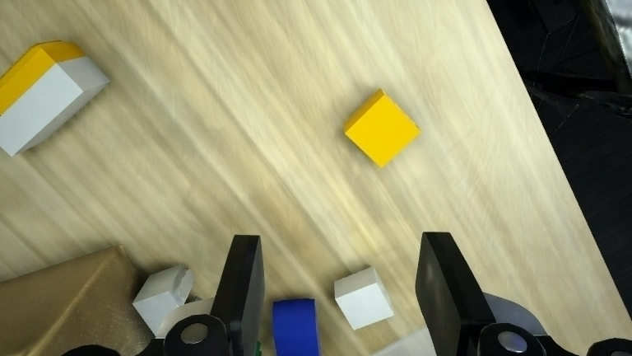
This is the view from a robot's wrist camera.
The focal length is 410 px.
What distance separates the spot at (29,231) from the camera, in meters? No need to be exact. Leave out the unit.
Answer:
0.30
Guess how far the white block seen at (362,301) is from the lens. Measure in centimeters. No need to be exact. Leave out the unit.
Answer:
29
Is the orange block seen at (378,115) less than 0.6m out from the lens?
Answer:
Yes.
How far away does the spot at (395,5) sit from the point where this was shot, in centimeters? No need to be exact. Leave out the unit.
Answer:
24
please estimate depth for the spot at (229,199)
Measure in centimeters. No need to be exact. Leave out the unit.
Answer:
29
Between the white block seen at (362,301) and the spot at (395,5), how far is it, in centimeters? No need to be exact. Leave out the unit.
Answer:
19
